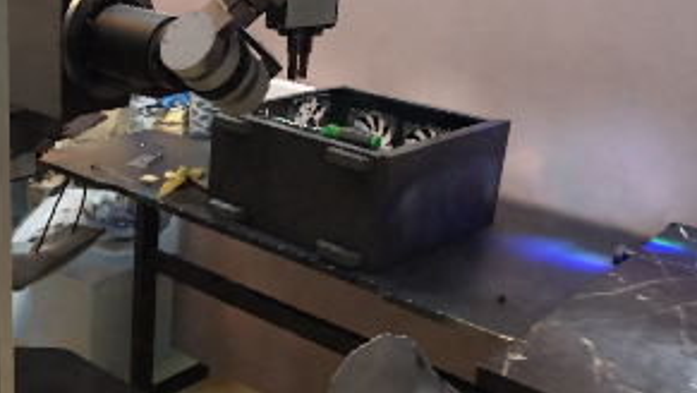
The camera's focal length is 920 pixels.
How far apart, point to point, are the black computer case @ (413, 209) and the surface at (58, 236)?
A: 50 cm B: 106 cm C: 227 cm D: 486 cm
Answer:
B
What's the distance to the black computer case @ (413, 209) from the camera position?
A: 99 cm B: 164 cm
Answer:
B
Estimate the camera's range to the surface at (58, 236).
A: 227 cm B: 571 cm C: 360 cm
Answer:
A
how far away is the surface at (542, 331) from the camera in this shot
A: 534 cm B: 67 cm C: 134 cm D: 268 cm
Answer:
C
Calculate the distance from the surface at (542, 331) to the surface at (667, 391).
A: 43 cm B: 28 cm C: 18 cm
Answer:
C
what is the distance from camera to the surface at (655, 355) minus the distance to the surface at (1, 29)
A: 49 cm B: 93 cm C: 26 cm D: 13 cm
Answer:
C
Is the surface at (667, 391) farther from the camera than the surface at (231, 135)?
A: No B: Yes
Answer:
A
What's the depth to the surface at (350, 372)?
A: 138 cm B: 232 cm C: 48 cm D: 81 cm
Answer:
A
